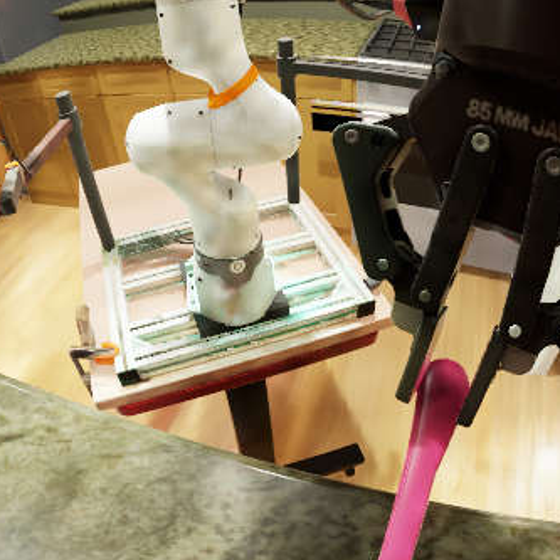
further back: the surface at column 364, row 449 or the surface at column 416, row 338 = surface at column 364, row 449
the surface at column 21, row 518 camera depth (m) = 0.459
viewer distance to the surface at column 116, row 486 (m) = 0.496
distance camera to the surface at column 436, row 163 (m) = 0.160
the surface at column 475, row 463 camera depth (m) = 1.416
camera range to the surface at column 550, row 318 (m) = 0.152
real distance the surface at column 550, row 318 to the surface at column 21, row 518 (m) = 0.565
straight-line distance the surface at column 436, row 163 to the surface at column 116, row 486 (m) = 0.496
